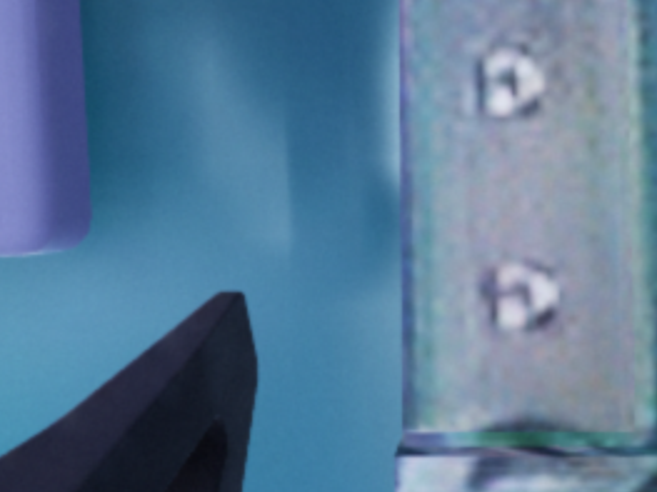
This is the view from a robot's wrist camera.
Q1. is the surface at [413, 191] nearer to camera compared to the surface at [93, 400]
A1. no

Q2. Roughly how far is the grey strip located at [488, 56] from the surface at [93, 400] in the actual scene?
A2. The straight-line distance between the grey strip located at [488, 56] and the surface at [93, 400] is 6.8 centimeters.

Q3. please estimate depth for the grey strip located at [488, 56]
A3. The depth at the grey strip located at [488, 56] is 12.5 centimeters.

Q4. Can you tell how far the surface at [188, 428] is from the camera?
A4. The surface at [188, 428] has a depth from the camera of 9.7 centimeters.

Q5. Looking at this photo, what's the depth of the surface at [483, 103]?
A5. Relative to the camera, the surface at [483, 103] sits at a depth of 12.6 centimeters.

